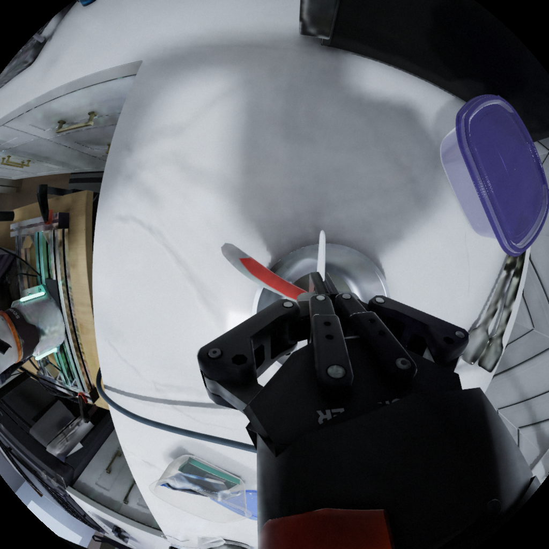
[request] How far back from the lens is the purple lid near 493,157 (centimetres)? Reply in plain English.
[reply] The camera is 14.3 centimeters from the purple lid near 493,157.
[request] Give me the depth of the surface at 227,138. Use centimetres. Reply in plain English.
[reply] 20.5 centimeters from the camera.
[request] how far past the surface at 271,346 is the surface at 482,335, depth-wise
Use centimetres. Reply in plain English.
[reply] The gap is 8.9 centimeters.
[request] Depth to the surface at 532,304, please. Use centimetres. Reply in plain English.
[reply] It's 20.7 centimeters away.
